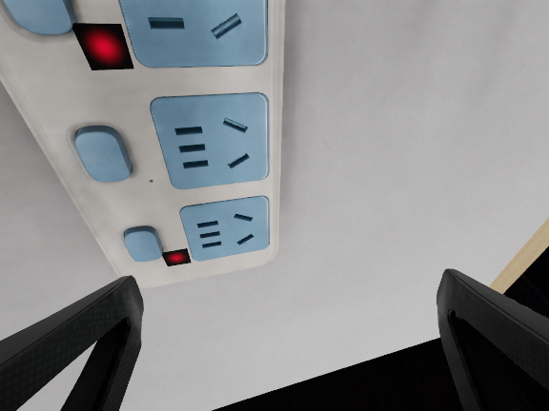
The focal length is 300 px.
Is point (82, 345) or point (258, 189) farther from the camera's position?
point (258, 189)

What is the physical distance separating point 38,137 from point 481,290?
128 mm

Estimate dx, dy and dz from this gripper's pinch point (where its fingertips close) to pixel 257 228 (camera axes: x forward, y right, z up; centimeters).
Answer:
(3.8, -1.2, 1.7)

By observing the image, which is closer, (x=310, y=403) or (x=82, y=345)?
(x=82, y=345)

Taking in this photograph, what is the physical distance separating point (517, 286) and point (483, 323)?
4.294ft

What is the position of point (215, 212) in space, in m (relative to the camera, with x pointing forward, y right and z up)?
(0.122, -0.022, -0.003)

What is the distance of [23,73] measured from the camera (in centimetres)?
7.9

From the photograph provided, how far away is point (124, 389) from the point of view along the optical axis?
8.8cm

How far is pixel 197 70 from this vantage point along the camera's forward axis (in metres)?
0.09

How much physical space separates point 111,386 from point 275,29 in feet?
0.34

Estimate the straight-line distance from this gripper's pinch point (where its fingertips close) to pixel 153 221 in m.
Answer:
0.06

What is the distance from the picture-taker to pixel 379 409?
3.243 ft

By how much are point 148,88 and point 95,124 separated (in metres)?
0.02

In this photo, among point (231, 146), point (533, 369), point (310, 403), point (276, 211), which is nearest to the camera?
point (533, 369)

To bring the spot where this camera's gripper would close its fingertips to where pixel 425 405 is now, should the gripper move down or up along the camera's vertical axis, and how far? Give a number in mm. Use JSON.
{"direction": "down", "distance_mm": 681}

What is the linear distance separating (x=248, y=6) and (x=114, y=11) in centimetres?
3.1

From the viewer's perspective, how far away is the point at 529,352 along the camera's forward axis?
56 mm

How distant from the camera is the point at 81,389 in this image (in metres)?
0.08

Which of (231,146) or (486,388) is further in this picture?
(231,146)

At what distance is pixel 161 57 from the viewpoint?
8.2cm

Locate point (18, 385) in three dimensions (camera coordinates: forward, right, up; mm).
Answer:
(59, -45, -32)

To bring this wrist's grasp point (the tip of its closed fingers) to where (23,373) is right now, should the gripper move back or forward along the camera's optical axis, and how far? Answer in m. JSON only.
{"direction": "back", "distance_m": 0.036}

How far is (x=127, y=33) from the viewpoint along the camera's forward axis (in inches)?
3.05

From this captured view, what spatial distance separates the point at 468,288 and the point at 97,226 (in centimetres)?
12.2

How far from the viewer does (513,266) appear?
0.37m

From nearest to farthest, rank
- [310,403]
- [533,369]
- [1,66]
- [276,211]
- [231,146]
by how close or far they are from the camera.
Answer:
1. [533,369]
2. [1,66]
3. [231,146]
4. [276,211]
5. [310,403]

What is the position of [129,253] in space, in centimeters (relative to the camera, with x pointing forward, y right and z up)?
(12.8, -5.7, -1.9)
